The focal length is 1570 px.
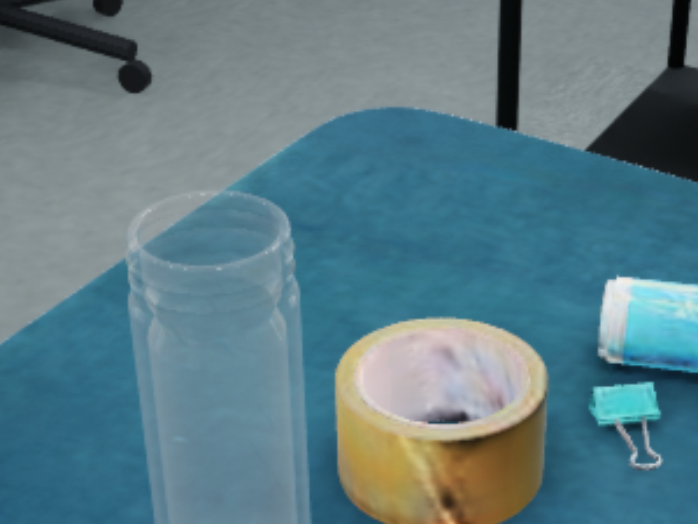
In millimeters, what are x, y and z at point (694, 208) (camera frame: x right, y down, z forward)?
(219, -34, 987)

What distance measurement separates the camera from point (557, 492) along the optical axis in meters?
0.750

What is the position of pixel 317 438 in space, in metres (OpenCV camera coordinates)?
(-0.016, 0.089, 0.791)

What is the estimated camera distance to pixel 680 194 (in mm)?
1003

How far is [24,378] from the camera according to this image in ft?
2.766

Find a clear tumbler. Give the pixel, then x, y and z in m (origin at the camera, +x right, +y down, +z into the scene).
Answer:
(243, 425), at (-0.041, 0.063, 0.612)

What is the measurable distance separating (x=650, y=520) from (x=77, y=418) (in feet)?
0.969

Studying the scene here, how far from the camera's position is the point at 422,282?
0.917 meters

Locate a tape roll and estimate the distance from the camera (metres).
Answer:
[513, 380], 0.759 metres

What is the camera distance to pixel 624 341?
0.816 m

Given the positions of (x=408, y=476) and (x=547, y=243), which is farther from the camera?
(x=547, y=243)

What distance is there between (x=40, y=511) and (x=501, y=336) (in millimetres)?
236

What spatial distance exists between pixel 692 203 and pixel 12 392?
438mm

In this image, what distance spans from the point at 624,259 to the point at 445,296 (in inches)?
4.57

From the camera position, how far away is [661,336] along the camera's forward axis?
810mm

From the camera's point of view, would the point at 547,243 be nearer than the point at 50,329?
No

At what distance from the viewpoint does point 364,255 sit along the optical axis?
94.6 cm

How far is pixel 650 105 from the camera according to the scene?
6.233ft
